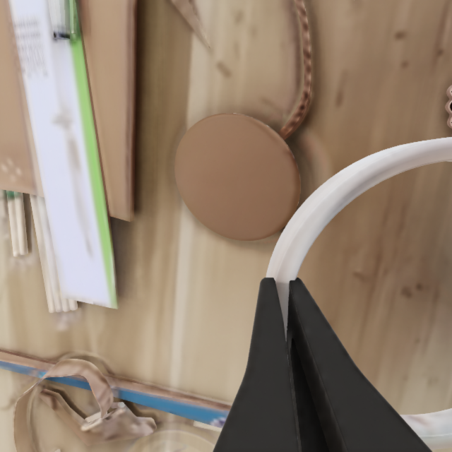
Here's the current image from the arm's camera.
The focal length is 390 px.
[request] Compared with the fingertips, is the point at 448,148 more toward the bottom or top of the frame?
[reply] The point at 448,148 is closer to the top edge than the fingertips.
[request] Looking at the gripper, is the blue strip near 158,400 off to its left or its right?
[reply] I'm going with left.
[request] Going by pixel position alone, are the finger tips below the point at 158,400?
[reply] No.
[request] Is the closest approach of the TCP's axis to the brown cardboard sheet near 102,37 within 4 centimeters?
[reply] no
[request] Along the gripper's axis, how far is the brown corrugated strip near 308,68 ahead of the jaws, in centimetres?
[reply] Looks like 13.0 centimeters.
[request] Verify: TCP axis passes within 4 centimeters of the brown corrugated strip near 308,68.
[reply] yes
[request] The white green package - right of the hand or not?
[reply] no
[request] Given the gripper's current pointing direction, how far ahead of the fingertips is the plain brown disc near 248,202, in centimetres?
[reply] Something like 10.3 centimeters.
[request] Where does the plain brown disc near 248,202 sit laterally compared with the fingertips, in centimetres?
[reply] Something like 0.2 centimeters left.
